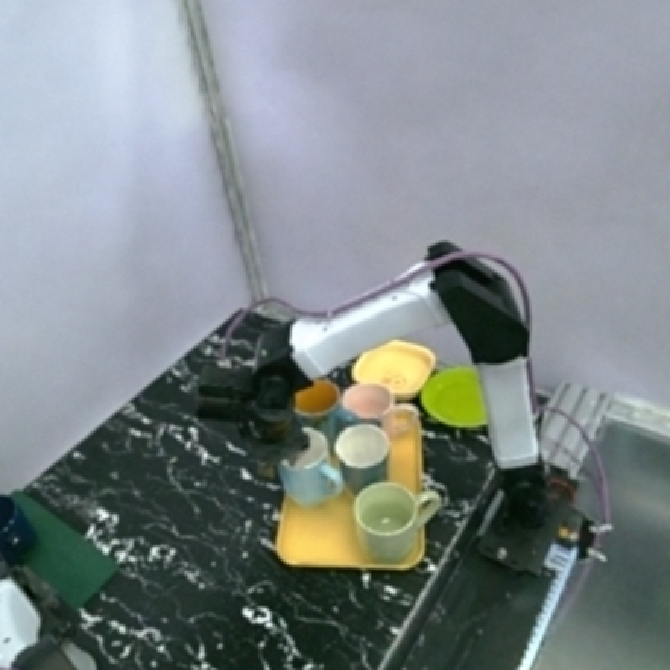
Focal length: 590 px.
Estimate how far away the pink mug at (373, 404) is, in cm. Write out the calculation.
Physical size ≈ 12.1 cm
Edge pixels: (349, 388), (407, 428)
Size in pixels = sqrt((407 - 349)^2 + (428 - 388)^2) = 70 px
Distance from the camera = focal length * physical size / size in pixels = 590 * 12.1 / 70 = 102.0 cm
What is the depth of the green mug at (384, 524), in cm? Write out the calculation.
Physical size ≈ 11.1 cm
Edge pixels: (367, 556), (405, 488)
Size in pixels = sqrt((405 - 367)^2 + (556 - 488)^2) = 78 px
Distance from the camera = focal length * physical size / size in pixels = 590 * 11.1 / 78 = 84.0 cm
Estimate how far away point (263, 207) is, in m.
1.331
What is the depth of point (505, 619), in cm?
77.5
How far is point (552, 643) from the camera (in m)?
0.747
